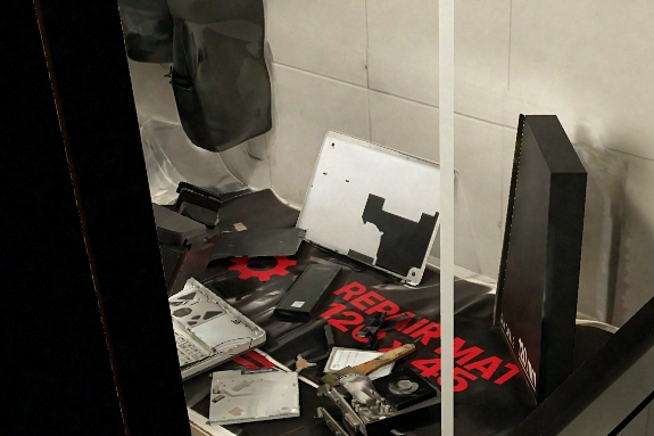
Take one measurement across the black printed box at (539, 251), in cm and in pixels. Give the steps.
Real size ≈ 39.6 cm
Endpoints: (528, 390), (550, 115)
Apparent size = sqrt((550 - 528)^2 + (390 - 115)^2) = 276 px
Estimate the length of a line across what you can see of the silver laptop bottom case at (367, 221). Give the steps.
Real size ≈ 21.8 cm
Endpoints: (354, 262), (392, 150)
Apparent size = sqrt((392 - 354)^2 + (262 - 150)^2) = 118 px
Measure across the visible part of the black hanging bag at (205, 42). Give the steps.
Real size ≈ 18.2 cm
Endpoints: (173, 45), (264, 37)
Apparent size = sqrt((264 - 173)^2 + (45 - 37)^2) = 91 px
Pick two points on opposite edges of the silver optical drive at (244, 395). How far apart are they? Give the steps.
Real size ≈ 12.7 cm
Endpoints: (210, 398), (299, 391)
Apparent size = sqrt((299 - 210)^2 + (398 - 391)^2) = 89 px
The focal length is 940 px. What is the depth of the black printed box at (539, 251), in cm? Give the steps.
Depth = focal length * real size / apparent size = 940 * 39.6 / 276 = 134.9 cm
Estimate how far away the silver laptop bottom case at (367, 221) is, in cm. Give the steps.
Depth = focal length * real size / apparent size = 940 * 21.8 / 118 = 173.7 cm
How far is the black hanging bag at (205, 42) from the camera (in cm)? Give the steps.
Depth = focal length * real size / apparent size = 940 * 18.2 / 91 = 188.0 cm
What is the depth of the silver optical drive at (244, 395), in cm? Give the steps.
Depth = focal length * real size / apparent size = 940 * 12.7 / 89 = 134.1 cm
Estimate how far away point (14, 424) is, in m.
0.537
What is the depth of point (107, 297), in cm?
56.1
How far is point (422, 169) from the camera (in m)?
1.677
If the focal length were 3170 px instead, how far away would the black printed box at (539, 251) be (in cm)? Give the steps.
Depth = focal length * real size / apparent size = 3170 * 39.6 / 276 = 454.8 cm
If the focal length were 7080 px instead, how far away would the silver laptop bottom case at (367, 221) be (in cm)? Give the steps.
Depth = focal length * real size / apparent size = 7080 * 21.8 / 118 = 1308.0 cm
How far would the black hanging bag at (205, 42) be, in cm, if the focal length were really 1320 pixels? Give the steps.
Depth = focal length * real size / apparent size = 1320 * 18.2 / 91 = 264.0 cm
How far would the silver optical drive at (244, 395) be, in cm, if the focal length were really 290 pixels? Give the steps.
Depth = focal length * real size / apparent size = 290 * 12.7 / 89 = 41.4 cm
